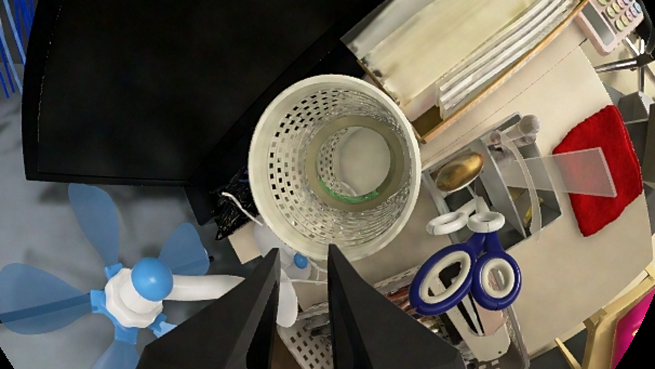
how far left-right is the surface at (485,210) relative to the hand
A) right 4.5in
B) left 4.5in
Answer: A
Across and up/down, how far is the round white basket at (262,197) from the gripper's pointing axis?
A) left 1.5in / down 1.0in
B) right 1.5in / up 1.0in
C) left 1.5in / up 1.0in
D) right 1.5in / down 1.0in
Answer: A
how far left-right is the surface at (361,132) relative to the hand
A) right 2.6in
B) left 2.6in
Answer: A
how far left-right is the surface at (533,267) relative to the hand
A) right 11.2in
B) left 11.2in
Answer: A
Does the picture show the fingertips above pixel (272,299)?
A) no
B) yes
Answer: B
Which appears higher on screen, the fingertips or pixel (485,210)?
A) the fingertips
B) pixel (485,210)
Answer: B
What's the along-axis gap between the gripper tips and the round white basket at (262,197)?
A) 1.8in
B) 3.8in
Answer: B
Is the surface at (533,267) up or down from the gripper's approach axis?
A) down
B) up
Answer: A
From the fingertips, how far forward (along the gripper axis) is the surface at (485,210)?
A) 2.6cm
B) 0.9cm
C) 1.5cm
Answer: A
